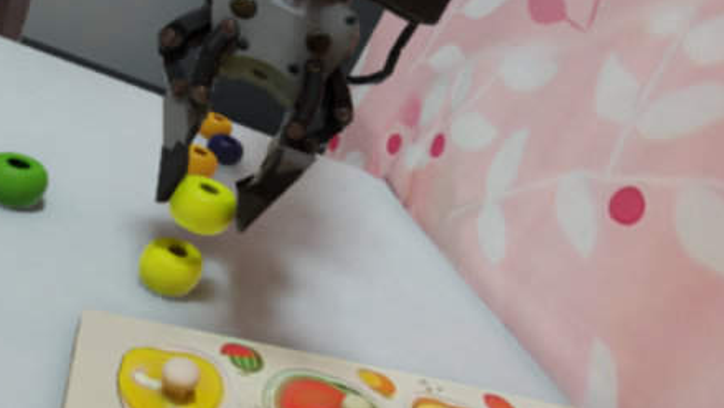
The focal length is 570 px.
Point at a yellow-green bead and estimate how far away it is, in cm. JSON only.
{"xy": [211, 212], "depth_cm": 26.2}
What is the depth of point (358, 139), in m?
0.732
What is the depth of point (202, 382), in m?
0.224
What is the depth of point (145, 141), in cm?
43.6
